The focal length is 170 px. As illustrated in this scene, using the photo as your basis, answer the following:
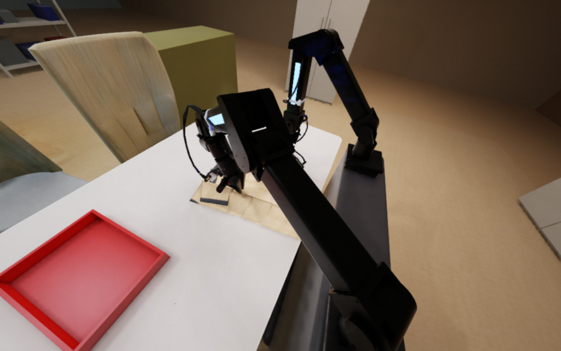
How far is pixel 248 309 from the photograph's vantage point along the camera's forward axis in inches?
17.24

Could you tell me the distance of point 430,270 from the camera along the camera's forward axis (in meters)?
1.299

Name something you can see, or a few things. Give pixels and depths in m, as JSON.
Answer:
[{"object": "box", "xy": [71, 305], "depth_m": 0.399}]

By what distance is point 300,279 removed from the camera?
2.039ft

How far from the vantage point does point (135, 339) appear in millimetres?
379

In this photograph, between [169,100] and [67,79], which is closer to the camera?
[67,79]

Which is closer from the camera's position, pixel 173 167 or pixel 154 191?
pixel 154 191

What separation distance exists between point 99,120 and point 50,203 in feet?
1.539

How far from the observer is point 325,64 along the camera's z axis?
46.5 centimetres

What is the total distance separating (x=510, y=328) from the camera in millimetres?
1110

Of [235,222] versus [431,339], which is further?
[431,339]

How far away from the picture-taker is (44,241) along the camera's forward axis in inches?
18.97

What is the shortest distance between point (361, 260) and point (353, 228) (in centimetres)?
25.5

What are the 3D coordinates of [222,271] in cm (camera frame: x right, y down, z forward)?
(-16.7, 27.6, 48.7)

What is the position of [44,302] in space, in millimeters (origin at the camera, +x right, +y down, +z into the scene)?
(-556, 298, 397)

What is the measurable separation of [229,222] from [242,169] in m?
0.377

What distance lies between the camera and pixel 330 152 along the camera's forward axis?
916 millimetres

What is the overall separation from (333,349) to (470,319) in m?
1.620
